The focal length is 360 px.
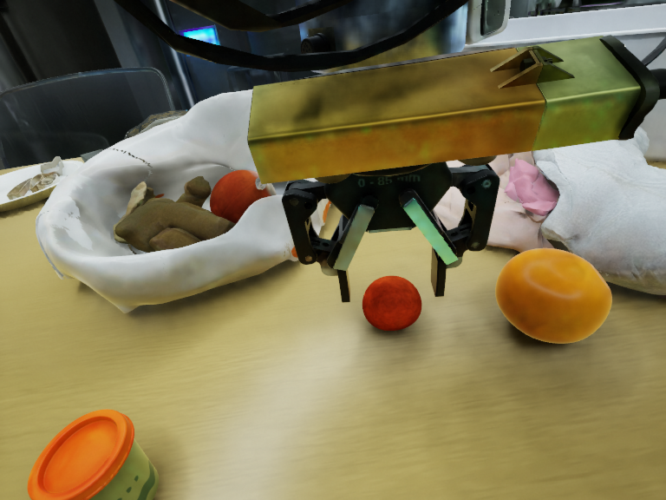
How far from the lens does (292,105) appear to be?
0.14 m

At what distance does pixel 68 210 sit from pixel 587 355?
496mm

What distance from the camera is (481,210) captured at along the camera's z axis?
23.8 centimetres

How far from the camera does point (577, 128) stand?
0.417ft

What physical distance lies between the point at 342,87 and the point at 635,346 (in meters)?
0.29

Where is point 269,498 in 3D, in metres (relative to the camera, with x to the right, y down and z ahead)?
(-0.038, 0.150, 0.216)

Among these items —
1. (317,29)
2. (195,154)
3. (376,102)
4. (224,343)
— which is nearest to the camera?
(376,102)

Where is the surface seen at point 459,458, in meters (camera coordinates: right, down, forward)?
(0.078, 0.128, 0.220)

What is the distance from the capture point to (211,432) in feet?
0.84

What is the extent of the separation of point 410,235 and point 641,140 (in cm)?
27.4

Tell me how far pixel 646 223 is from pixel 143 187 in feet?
1.67

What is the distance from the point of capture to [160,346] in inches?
13.03

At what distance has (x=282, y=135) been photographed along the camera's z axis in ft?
0.42

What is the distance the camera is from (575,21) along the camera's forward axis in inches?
25.86

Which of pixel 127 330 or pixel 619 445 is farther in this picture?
pixel 127 330

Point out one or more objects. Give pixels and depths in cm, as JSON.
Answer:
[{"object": "red tomato", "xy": [399, 311], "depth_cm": 28.3}, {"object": "orange fruit", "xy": [566, 302], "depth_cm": 24.4}, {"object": "pink cloth", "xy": [527, 185], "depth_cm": 38.4}]

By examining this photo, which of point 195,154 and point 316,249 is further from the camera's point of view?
point 195,154

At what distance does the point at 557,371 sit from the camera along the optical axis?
259 mm
